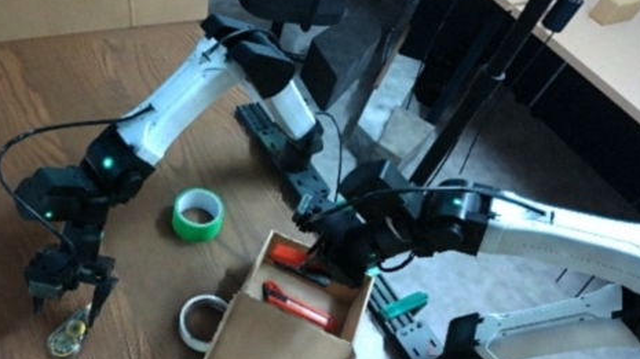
Prompt: To grasp the green tape roll seen at (200, 196), what opening width is needed (centimetres)? Roughly is fine. Answer in a sentence.
Response: Width-wise, the green tape roll seen at (200, 196) comes in at 9 centimetres.

Prompt: distance from camera to the white tape roll seen at (222, 306) (centimetres)? Roughly is fine. Answer in a sentence.
Response: From the viewpoint of this photo, the white tape roll seen at (222, 306) is 87 centimetres away.

Prompt: Let me know the depth of the red stapler. [centimetres] Roughly is fine. Answer in a sentence.
Response: The red stapler appears at a camera distance of 79 centimetres.

